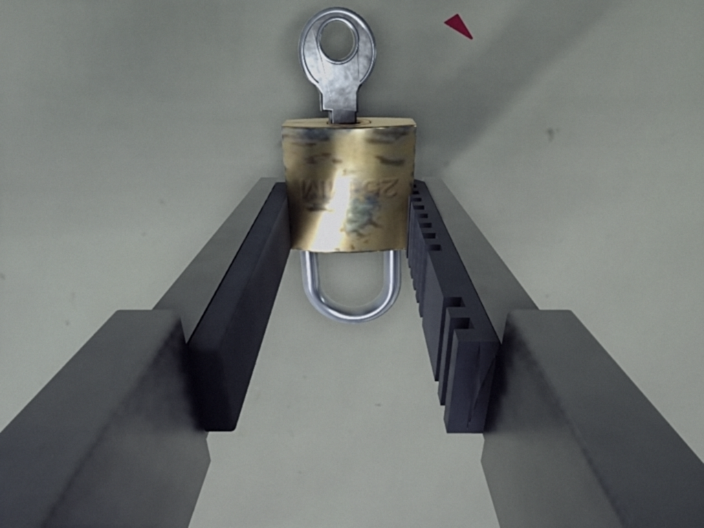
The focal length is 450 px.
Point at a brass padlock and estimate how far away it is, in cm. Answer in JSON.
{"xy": [366, 156], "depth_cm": 7.8}
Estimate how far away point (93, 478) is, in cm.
2.7
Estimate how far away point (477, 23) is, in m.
0.099
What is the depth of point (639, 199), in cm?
11.5
